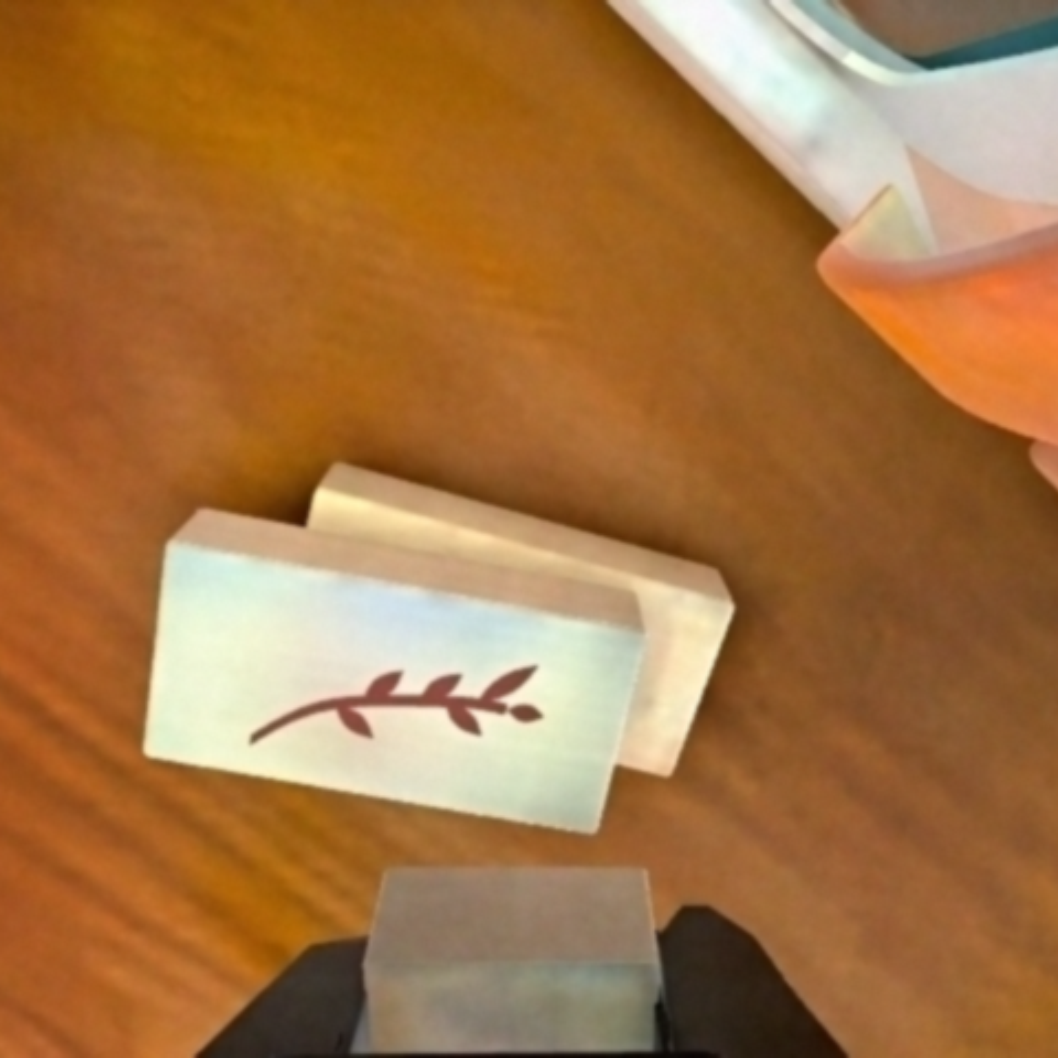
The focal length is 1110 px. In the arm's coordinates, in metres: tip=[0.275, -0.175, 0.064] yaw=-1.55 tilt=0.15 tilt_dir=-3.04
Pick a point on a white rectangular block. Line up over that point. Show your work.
White rectangular block: pixel (241, 611)
Spot straight below the gripper: (520, 743)
Offset right in the picture ≈ -0.035 m
Offset up in the picture ≈ 0.036 m
Picture right, in the arm's axes = (cos(yaw), sin(yaw)) = (cos(-1.55), sin(-1.55)) = (0.021, -1.000)
Picture up, in the arm's axes = (-sin(yaw), cos(yaw)) = (1.000, 0.021)
Move = offset right × picture right + offset up × picture up = -0.035 × (0.021, -1.000) + 0.036 × (1.000, 0.021) = (0.035, 0.036) m
Goal = tip + move = (0.275, -0.175) + (0.035, 0.036) = (0.310, -0.139) m
Length of the move = √(0.035² + 0.036²) = 0.050 m
Lined up already (within 0.02 m)? 0.050 ≥ 0.02, so no
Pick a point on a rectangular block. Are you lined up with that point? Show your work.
Rectangular block: pixel (691, 589)
Spot straight below the gripper: (520, 743)
Offset right in the picture ≈ 0.024 m
Offset up in the picture ≈ 0.032 m
Picture right, in the arm's axes = (cos(yaw), sin(yaw)) = (cos(-1.55), sin(-1.55)) = (0.021, -1.000)
Picture up, in the arm's axes = (-sin(yaw), cos(yaw)) = (1.000, 0.021)
Move = offset right × picture right + offset up × picture up = 0.024 × (0.021, -1.000) + 0.032 × (1.000, 0.021) = (0.033, -0.023) m
Goal = tip + move = (0.275, -0.175) + (0.033, -0.023) = (0.308, -0.198) m
Length of the move = √(0.033² + (-0.023)²) = 0.040 m
Lined up (within 0.02 m)? 0.040 ≥ 0.02, so no
